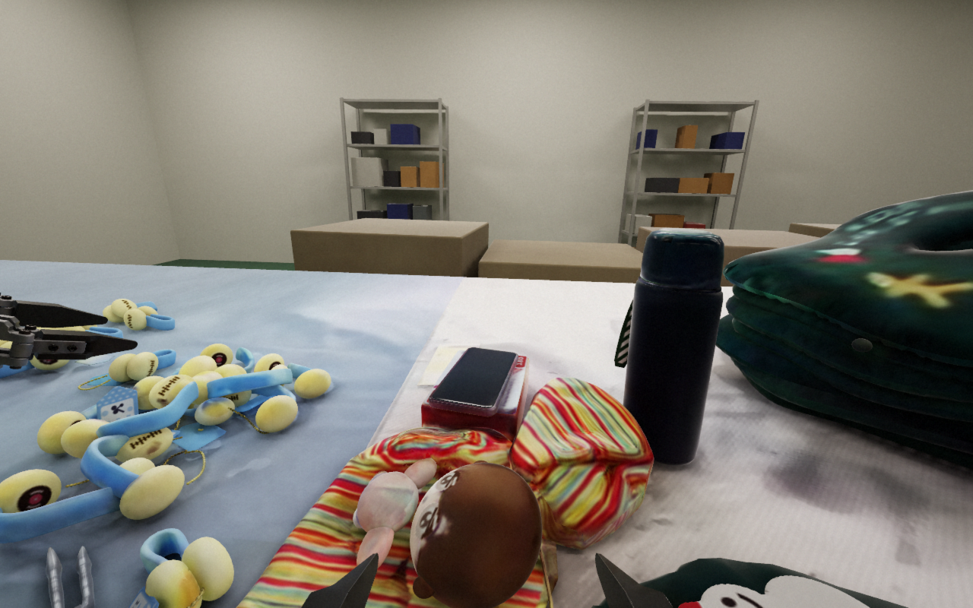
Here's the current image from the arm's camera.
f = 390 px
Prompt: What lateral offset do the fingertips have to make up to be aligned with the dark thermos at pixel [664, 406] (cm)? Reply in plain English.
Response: Should be 18.5 cm to the right.

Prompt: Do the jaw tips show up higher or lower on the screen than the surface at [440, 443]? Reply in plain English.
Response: In the photo, the jaw tips appear lower than the surface at [440, 443].

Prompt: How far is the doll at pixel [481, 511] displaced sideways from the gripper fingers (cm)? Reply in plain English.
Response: Around 0.4 cm to the left.

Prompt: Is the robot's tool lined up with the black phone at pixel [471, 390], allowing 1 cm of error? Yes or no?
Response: No

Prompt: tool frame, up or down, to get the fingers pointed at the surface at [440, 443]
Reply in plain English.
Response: To aim directly at the surface at [440, 443], the end effector must shift, in its own frame, down.

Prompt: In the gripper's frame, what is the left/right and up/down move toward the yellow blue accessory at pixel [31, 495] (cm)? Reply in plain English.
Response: You'd move 39.2 cm to the left and 5.4 cm down.

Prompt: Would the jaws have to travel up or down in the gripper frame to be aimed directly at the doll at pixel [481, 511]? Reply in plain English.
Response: The gripper should go down.

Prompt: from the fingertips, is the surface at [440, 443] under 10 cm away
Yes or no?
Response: No

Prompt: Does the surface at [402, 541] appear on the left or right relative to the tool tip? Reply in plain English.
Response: Pretty sure it's left.

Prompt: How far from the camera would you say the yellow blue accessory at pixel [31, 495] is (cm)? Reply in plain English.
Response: 33.5 cm.

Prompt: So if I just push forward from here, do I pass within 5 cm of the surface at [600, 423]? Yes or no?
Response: No

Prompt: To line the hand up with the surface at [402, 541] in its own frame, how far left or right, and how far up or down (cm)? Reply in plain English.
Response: In gripper coordinates, pointing the fingers straight at the surface at [402, 541] calls for a shift of 6.9 cm to the left and 8.5 cm down.

